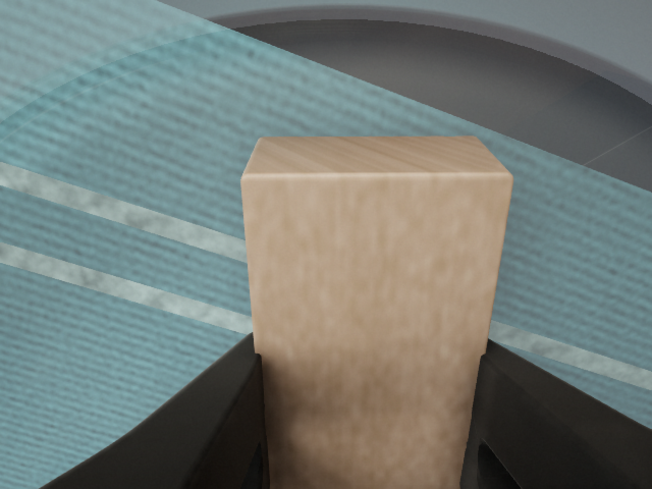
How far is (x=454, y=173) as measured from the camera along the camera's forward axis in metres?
0.052

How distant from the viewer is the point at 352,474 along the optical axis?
0.071m

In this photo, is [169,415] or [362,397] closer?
[169,415]

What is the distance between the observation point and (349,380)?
0.208 feet

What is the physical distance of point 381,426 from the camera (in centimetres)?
6.7

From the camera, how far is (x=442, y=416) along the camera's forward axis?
0.066 metres

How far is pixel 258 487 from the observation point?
0.062 m

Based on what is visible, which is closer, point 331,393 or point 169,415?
point 169,415

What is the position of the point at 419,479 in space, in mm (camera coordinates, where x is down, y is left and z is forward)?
(32, -13, 71)

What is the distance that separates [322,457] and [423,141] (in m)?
0.042

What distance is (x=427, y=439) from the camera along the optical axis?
2.66 inches

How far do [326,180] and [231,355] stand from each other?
24 mm

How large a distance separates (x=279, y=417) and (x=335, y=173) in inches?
1.28

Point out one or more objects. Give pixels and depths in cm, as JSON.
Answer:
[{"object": "brown wooden block", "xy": [388, 342], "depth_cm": 6.1}]

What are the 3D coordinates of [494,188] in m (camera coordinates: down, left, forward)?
(-0.005, -0.017, 0.052)

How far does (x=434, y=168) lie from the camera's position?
53 millimetres
